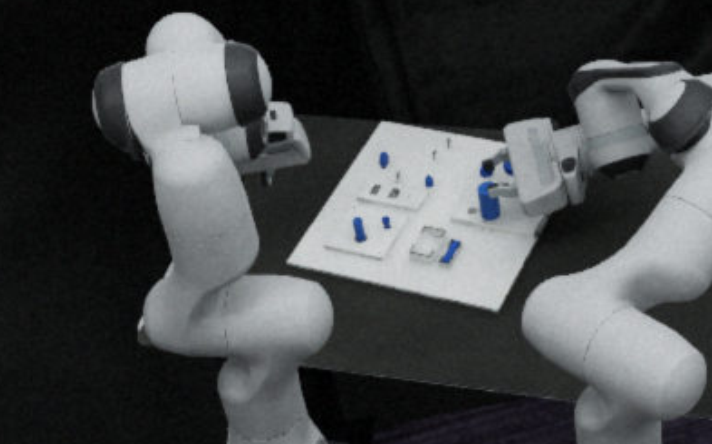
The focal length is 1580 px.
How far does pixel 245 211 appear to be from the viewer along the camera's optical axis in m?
1.951

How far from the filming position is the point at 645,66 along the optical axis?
2.310 metres

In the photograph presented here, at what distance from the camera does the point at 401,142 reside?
283.4 cm

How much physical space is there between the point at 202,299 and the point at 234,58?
31.8cm

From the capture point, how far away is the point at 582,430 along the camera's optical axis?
6.630 feet

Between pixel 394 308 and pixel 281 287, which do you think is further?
pixel 394 308

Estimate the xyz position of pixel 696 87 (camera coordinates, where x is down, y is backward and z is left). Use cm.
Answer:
(-17.3, -203.1, -44.0)

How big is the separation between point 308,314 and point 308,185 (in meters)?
0.787

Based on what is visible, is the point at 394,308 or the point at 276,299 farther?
the point at 394,308

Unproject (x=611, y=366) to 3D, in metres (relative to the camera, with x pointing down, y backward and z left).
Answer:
(0.174, -1.893, -0.307)

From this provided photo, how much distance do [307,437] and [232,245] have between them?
0.404 metres

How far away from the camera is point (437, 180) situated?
8.998 ft

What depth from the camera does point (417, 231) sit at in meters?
2.656

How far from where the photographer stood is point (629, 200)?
264.0 cm

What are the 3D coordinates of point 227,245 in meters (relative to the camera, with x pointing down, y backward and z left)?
(0.029, -1.945, 0.158)

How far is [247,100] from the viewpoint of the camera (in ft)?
6.236

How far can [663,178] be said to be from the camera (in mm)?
2666

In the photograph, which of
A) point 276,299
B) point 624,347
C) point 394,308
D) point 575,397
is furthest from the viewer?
point 394,308

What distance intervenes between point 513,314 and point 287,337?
56.4 centimetres

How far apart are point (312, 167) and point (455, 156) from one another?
260 millimetres

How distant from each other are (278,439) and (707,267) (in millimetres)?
648

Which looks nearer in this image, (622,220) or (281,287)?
(281,287)

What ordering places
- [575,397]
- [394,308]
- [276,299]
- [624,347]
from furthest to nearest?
[394,308] > [575,397] > [276,299] > [624,347]
